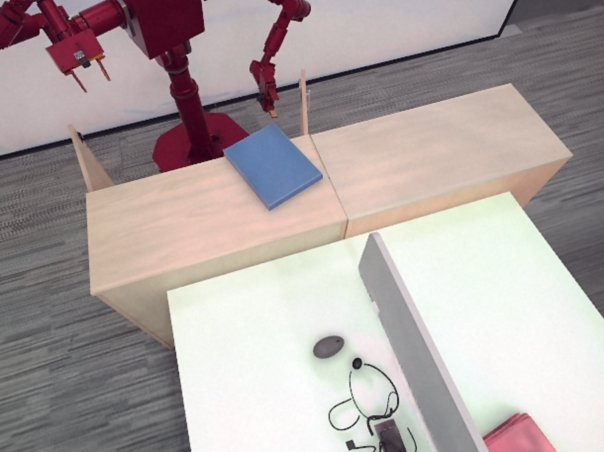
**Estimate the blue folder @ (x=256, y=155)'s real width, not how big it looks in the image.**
about 0.25 m

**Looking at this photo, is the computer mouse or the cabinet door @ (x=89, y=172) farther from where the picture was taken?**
the cabinet door

